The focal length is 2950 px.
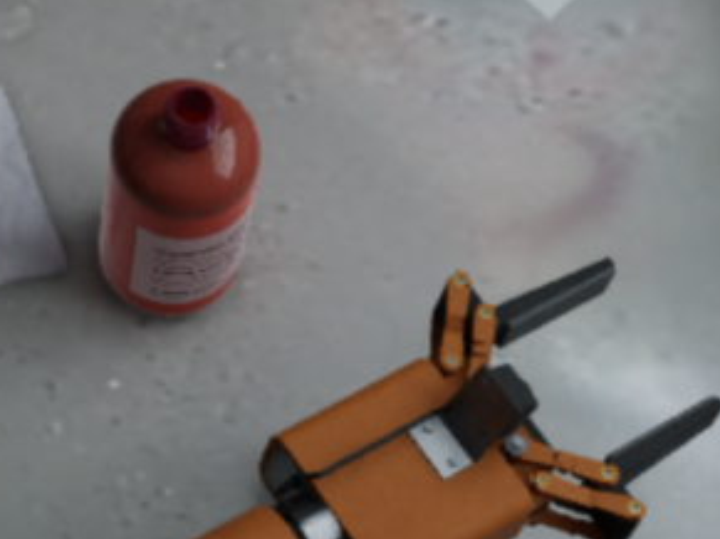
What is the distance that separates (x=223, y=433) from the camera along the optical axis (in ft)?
4.618

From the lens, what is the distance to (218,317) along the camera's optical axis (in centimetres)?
143.4

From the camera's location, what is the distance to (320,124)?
58.53 inches

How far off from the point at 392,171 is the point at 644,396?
16.9 centimetres

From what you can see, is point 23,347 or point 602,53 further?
point 602,53

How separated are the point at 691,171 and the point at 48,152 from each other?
1.067 feet

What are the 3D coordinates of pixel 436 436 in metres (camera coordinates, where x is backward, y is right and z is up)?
(-1.254, 0.032, -0.071)

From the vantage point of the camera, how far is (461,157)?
1.489 m

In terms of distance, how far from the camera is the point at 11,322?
4.653 feet

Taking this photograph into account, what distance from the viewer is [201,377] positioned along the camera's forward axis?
1419 mm

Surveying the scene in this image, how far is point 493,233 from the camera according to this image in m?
1.473

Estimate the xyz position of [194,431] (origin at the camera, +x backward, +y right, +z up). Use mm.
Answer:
(-1406, -79, -77)

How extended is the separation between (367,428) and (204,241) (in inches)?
5.92

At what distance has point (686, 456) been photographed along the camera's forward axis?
143.4cm

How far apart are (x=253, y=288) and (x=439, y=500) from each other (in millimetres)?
236
